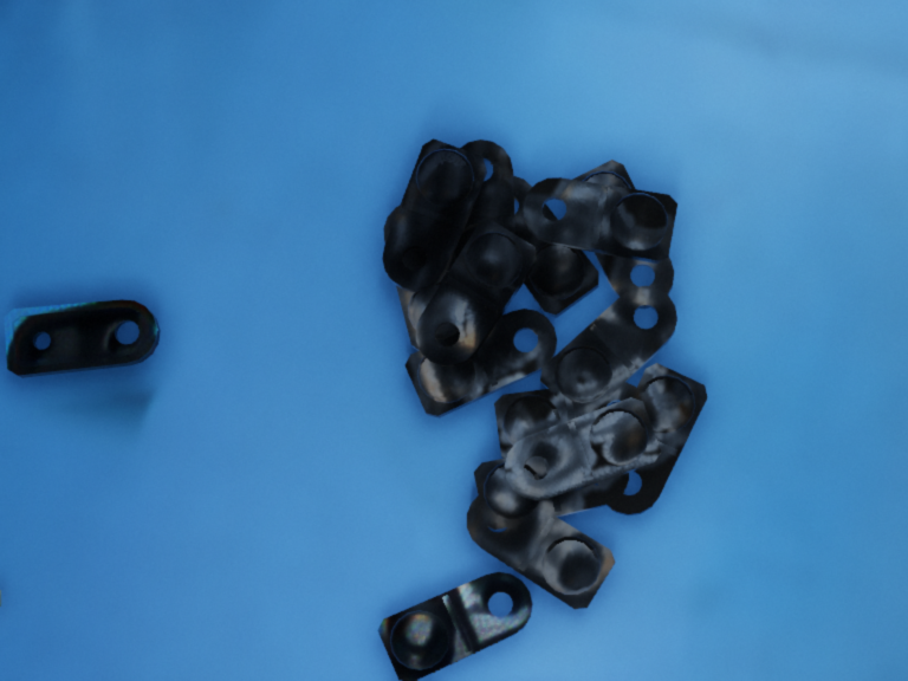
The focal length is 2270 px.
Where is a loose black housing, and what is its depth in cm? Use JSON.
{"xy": [95, 345], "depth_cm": 65.5}
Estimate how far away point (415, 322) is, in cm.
64.9
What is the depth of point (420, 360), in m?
0.652
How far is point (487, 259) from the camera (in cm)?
64.2
